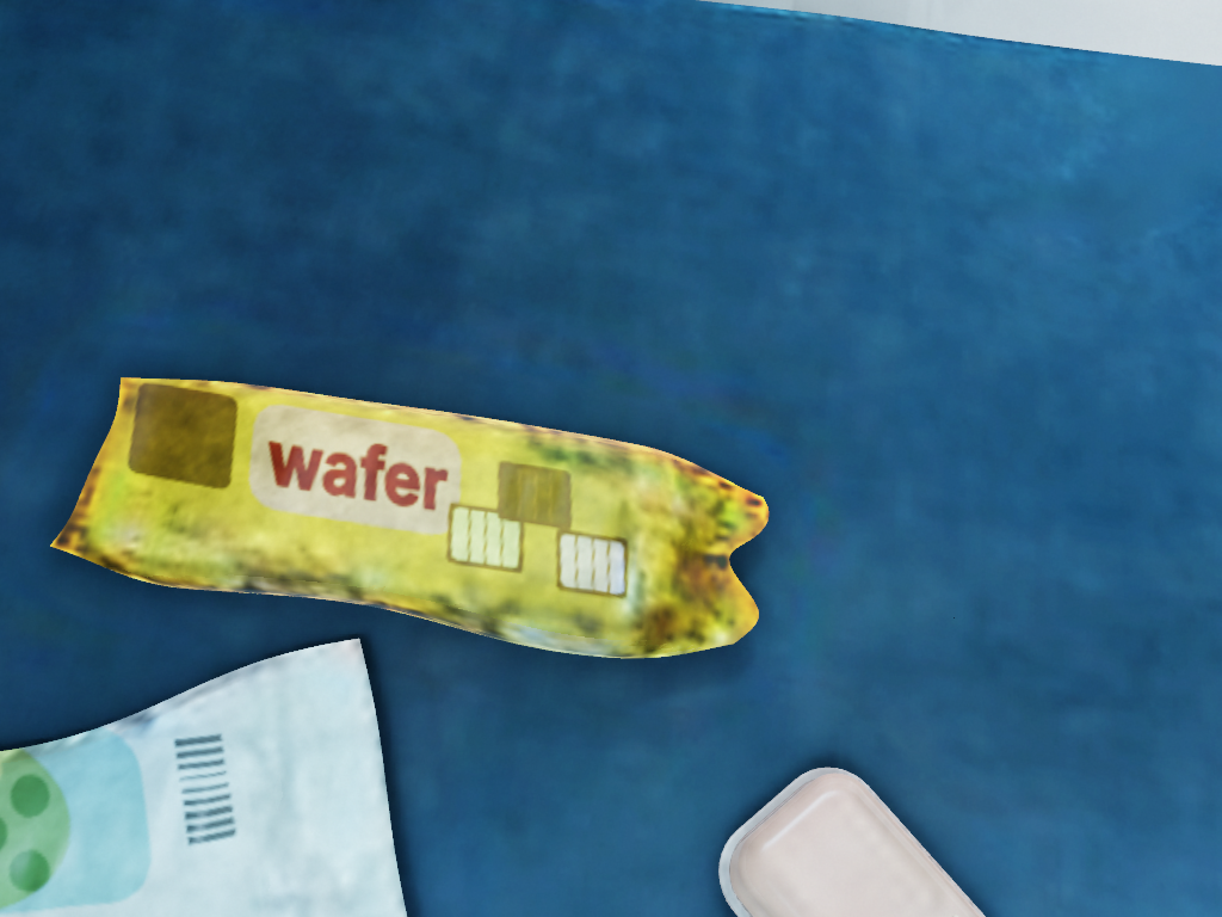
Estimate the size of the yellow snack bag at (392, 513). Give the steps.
True span: about 20.1 cm
Opposite edges: (94, 463), (732, 570)
Span in pixels = sqrt((732 - 94)^2 + (570 - 463)^2) = 647 px
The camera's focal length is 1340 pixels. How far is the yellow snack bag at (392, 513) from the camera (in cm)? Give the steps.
Distance from the camera = focal length * true span / span in pixels = 1340 * 20.1 / 647 = 41.6 cm
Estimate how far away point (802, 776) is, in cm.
38.3
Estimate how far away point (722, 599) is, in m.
0.399
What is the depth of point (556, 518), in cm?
39.0
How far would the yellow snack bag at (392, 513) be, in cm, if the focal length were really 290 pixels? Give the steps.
Distance from the camera = focal length * true span / span in pixels = 290 * 20.1 / 647 = 9.0 cm
